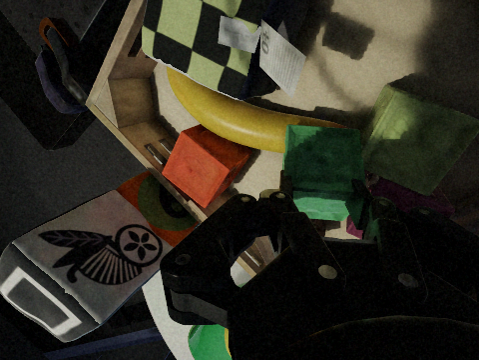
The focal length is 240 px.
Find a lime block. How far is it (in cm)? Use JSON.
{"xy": [413, 130], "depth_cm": 15.1}
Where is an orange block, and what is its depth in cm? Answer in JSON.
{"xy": [193, 171], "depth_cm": 21.8}
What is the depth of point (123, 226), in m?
0.202
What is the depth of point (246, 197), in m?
0.123
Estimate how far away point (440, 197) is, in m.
0.176
